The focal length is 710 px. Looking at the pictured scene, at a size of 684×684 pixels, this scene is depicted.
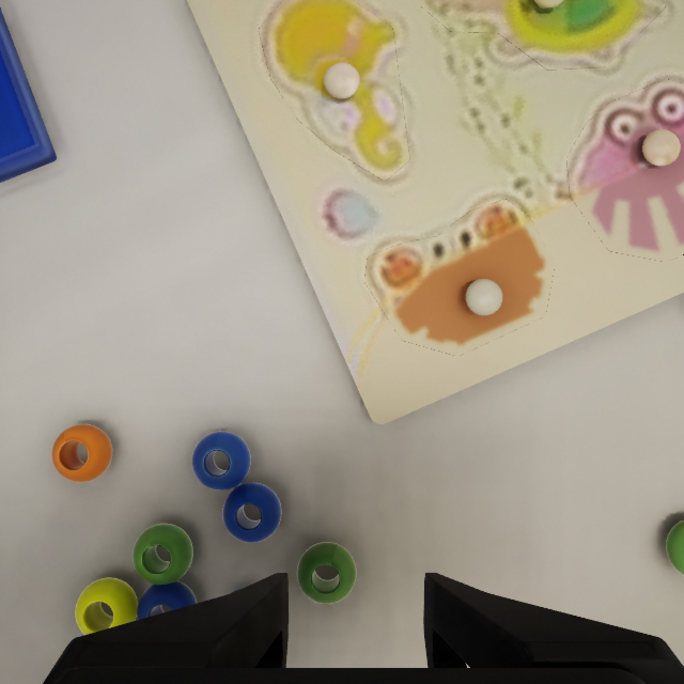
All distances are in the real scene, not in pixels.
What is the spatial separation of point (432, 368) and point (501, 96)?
95 mm

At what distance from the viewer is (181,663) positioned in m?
0.081

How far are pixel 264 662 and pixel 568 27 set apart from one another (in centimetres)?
21.7

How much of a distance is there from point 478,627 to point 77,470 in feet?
0.514

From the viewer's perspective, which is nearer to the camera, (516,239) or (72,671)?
(72,671)

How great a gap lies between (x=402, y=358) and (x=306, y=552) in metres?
0.070

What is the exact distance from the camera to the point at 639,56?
0.238 m

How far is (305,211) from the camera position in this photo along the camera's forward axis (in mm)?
237

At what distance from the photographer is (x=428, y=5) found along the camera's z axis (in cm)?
24.1

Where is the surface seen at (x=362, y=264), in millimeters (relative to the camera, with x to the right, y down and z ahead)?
(7, -26, 236)

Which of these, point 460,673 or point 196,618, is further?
point 196,618

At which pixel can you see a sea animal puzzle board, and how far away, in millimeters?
(463, 148), 237 millimeters

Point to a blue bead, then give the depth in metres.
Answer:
[211, 481], 0.223 metres

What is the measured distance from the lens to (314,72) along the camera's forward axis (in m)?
0.240

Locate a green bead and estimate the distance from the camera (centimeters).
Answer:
(306, 563), 22.2 centimeters

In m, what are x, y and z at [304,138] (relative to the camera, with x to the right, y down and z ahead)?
(-0.013, -0.069, 0.239)

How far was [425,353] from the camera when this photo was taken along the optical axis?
23.3 cm

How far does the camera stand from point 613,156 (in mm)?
236

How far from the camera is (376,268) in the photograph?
23.5 cm

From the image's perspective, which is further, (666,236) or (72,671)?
(666,236)
